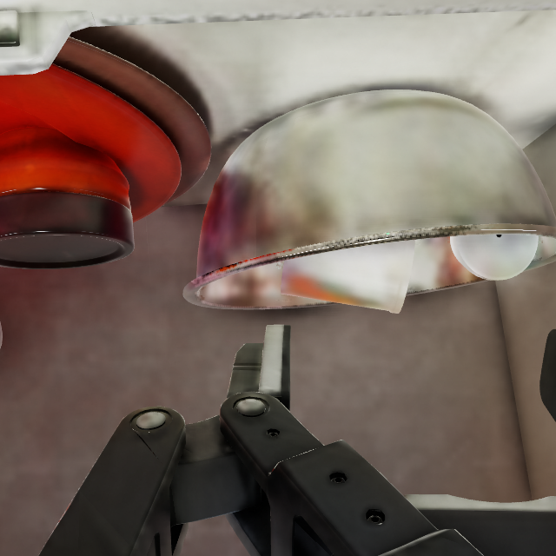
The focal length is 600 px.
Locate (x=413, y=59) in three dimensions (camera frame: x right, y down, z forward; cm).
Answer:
(5.3, -8.5, 23.0)

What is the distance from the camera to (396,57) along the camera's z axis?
0.747ft

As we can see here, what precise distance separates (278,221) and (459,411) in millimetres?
222

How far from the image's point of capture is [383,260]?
0.23 metres

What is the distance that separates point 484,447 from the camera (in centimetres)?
37.6

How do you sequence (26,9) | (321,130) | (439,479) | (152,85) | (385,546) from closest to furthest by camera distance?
1. (385,546)
2. (26,9)
3. (152,85)
4. (321,130)
5. (439,479)

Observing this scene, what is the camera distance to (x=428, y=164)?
0.21 m

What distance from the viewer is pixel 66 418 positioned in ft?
1.17

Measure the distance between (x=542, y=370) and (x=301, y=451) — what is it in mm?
88

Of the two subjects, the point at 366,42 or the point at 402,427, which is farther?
the point at 402,427

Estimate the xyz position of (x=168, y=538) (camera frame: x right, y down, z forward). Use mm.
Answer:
(-19, 44, 102)

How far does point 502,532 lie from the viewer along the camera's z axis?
86mm

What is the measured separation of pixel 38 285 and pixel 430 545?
340 mm

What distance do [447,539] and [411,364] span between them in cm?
31.6

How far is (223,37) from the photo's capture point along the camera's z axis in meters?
0.20

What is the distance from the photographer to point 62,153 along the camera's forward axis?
0.23m

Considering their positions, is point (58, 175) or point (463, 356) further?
point (463, 356)
